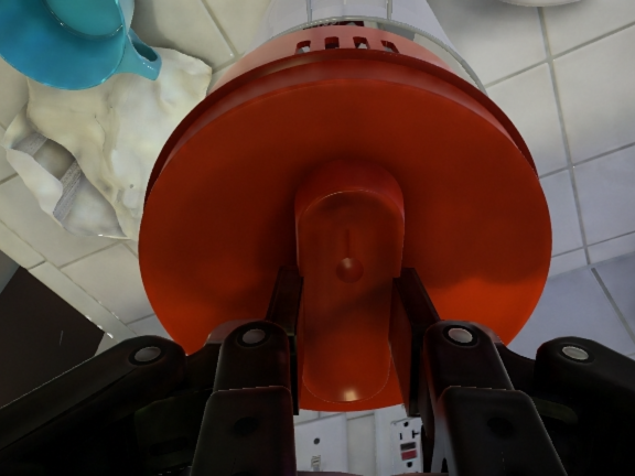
Prompt: Check whether the distance from the camera to the surface at (291, 92) is below 30 cm.
Response: Yes.

Prompt: Looking at this photo, what's the depth of the surface at (411, 235) in cm? Round it. Number only.
Response: 13

Prompt: Tell me the distance from the viewpoint to the surface at (33, 84). I need it in cm. Round it. Number only.
Response: 38

Prompt: Given the surface at (269, 247) and the surface at (122, 380), return the one farther from the camera.
Response: surface at (269, 247)

Prompt: Depth to the surface at (399, 131), please. I need it in cm. Round it. Number only.
Response: 11

Prompt: How far are the surface at (411, 235) and the surface at (122, 380) from each other in cm? Round it. Number only.
Response: 8

